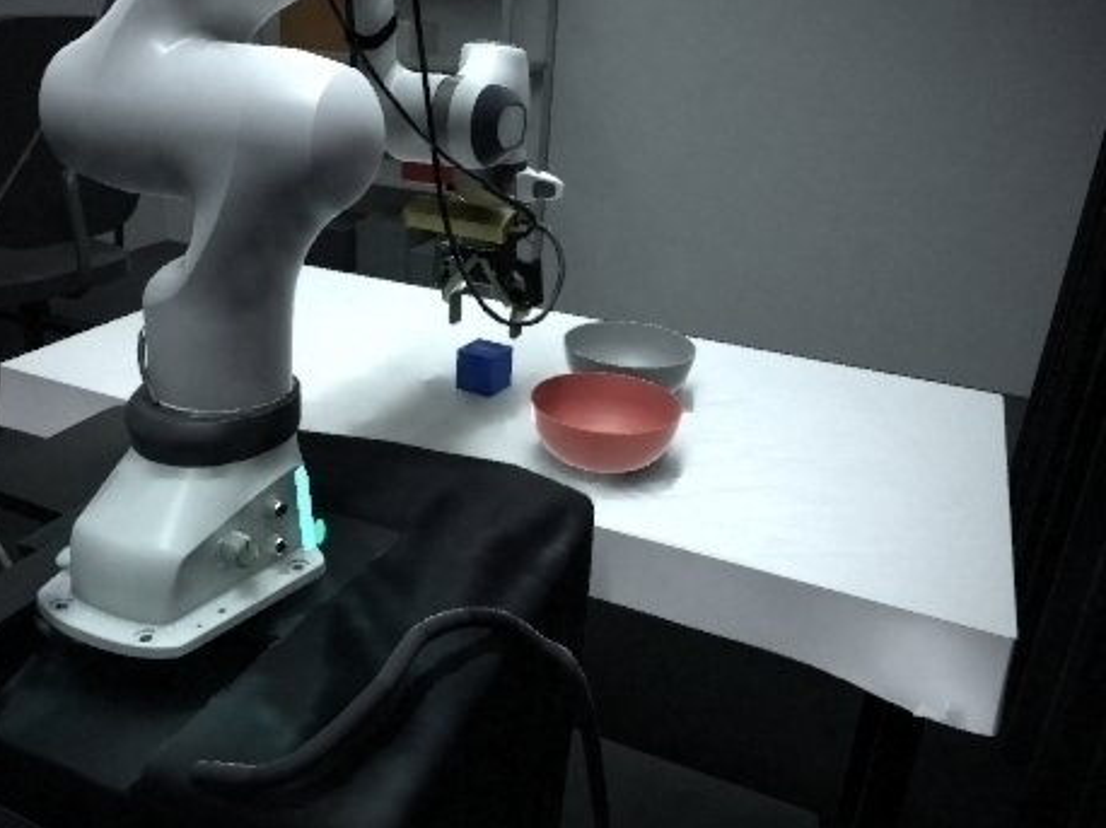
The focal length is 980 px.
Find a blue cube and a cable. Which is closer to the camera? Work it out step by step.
Blue cube: pixel (479, 358), depth: about 125.3 cm
Cable: pixel (242, 773), depth: about 57.1 cm
Compare the depths: 57.1 < 125.3
Answer: cable
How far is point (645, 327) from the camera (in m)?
1.353
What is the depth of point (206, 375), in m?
0.696
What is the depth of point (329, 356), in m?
1.378
